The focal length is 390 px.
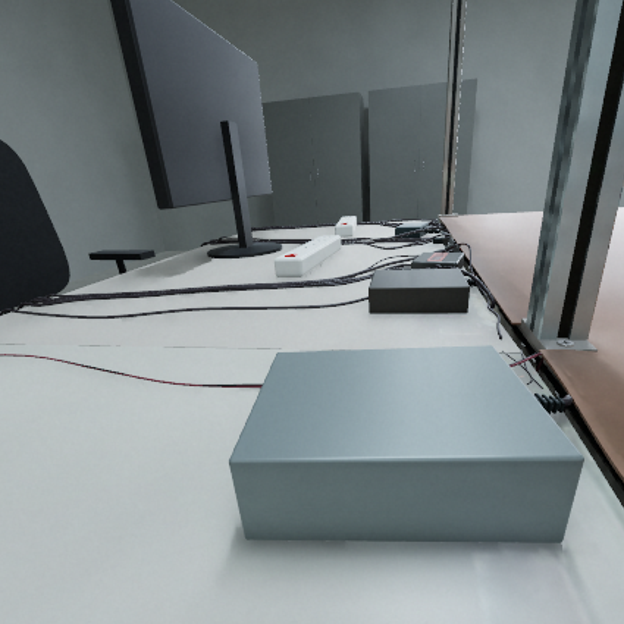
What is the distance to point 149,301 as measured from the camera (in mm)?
641

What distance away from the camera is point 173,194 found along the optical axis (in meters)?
0.770

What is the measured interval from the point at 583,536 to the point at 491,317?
31.0 centimetres

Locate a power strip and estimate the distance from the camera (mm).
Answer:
(298, 267), 717 mm

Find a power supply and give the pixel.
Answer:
(336,480)

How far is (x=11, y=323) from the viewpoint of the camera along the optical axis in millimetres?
580

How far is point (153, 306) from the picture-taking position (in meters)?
0.613

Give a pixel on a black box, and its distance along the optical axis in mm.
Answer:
(419, 294), 469 mm

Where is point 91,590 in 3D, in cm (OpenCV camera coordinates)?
(-9.7, 12.6, 16.2)

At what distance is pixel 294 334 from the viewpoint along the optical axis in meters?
0.447

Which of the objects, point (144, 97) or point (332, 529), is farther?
point (144, 97)

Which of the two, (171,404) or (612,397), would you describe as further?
(171,404)

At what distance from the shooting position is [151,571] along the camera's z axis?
0.168m

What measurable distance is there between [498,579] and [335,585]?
0.069m

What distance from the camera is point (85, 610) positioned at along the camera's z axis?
0.505ft

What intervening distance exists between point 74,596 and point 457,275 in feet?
1.601

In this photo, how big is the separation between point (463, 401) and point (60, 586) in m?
0.209

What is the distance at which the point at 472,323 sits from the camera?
43.3 centimetres

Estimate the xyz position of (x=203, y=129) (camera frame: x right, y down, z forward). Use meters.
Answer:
(-0.223, -0.372, 0.889)

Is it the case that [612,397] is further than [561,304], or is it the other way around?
[561,304]
